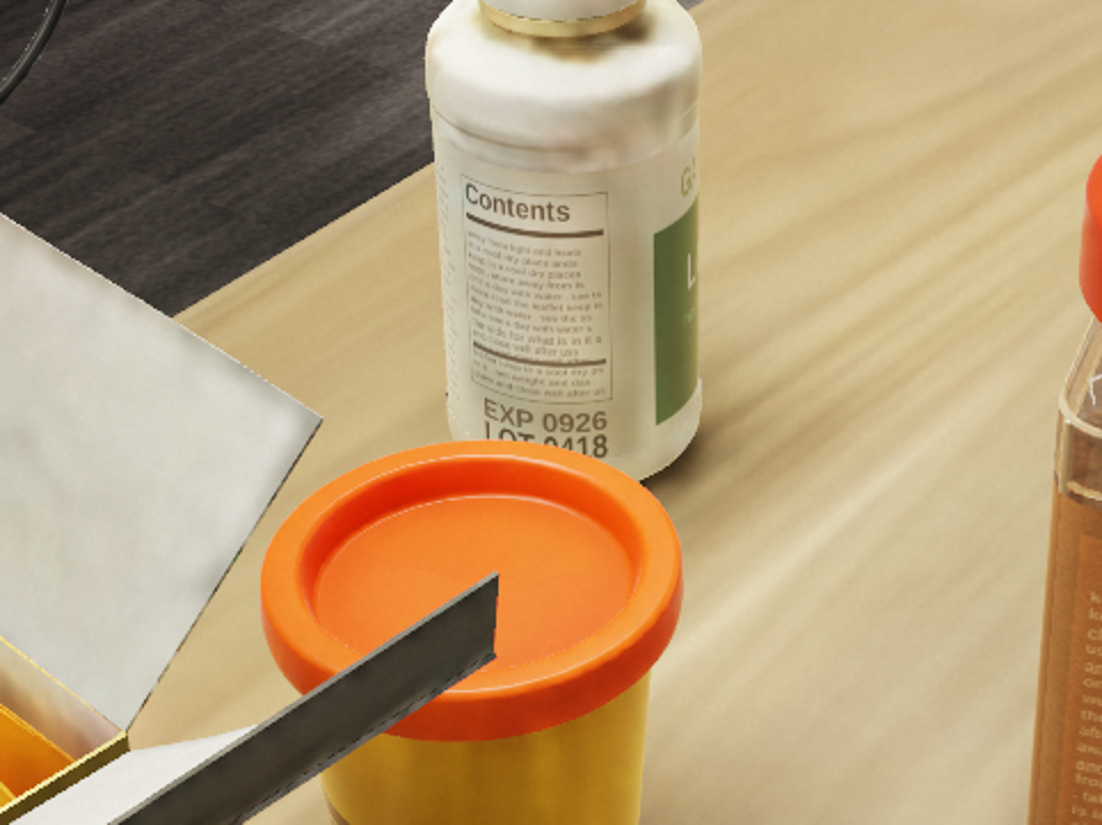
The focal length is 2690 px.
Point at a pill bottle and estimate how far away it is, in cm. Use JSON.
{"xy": [588, 190], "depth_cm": 40.6}
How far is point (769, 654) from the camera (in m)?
0.402
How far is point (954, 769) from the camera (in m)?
0.381
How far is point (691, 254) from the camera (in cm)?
42.8
